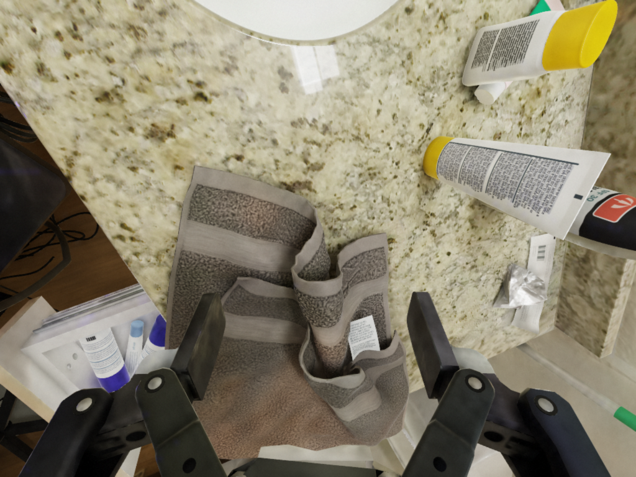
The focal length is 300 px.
[request] Tell me: the point at (87, 280) or the white tube at (556, 186), which is nearer the camera?
(A) the white tube at (556, 186)
(B) the point at (87, 280)
[reply] (A) the white tube at (556, 186)
[request] what depth is the point at (200, 141) at
(A) 0.271 m
(B) 0.571 m
[reply] (A) 0.271 m
[request] I need the actual distance from the white tube at (556, 186) to the point at (87, 280), not the on-screen one.
(A) 0.680 m
(B) 1.379 m
[reply] (B) 1.379 m
[request] What depth would a depth sensor at the camera report for the point at (427, 343)?
(A) 0.114 m
(B) 0.195 m
[reply] (A) 0.114 m
